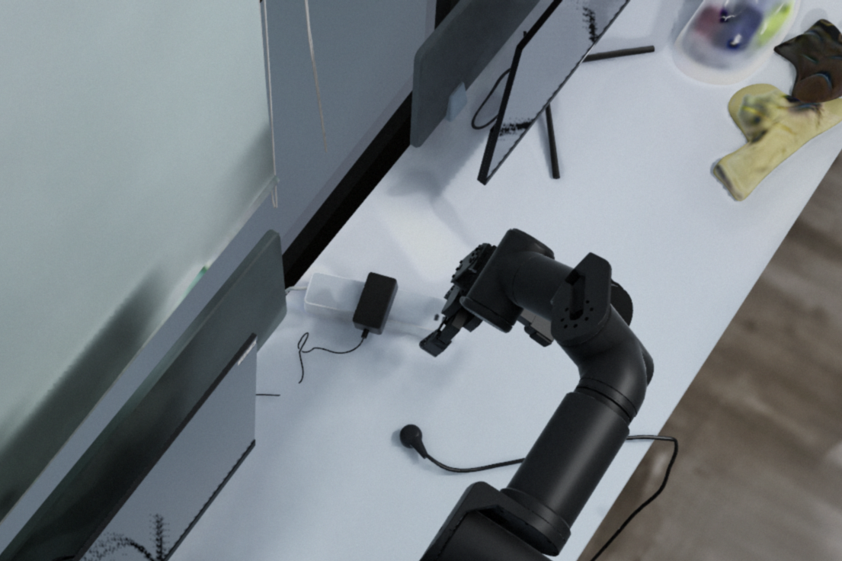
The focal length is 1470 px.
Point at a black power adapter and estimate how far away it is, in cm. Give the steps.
Position in the image: (374, 300)
Endpoints: (363, 337), (384, 275)
Size in the image = √((384 - 363)² + (337 - 275)²) = 65 px
Real size ≈ 10.2 cm
Depth = focal length × real size / size in the image = 1470 × 10.2 / 65 = 230.7 cm
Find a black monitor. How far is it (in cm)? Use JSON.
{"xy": [552, 36], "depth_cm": 214.6}
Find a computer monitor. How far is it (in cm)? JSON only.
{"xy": [187, 490], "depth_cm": 192.4}
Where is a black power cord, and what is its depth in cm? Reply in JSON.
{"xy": [615, 534], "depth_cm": 253.5}
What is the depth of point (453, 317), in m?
2.15
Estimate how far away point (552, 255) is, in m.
1.94
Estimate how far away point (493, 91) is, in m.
2.51
